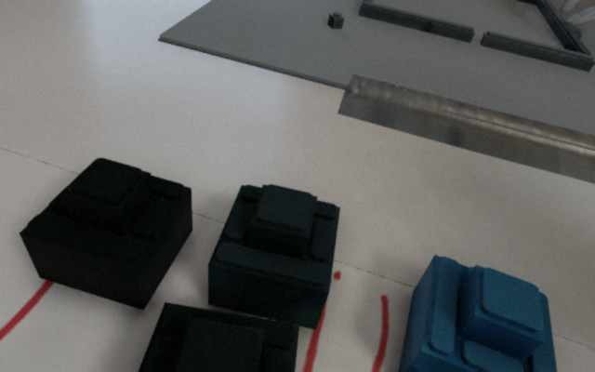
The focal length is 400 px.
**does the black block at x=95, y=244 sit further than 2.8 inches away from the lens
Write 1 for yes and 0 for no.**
1

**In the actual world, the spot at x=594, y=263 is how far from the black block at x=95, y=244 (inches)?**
6.8 inches

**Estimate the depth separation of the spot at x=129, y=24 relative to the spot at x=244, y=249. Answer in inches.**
5.6 inches

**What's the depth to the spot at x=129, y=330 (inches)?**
4.3 inches

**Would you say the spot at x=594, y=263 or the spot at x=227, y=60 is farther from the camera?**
the spot at x=227, y=60

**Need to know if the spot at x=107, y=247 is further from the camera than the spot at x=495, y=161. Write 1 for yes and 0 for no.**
0

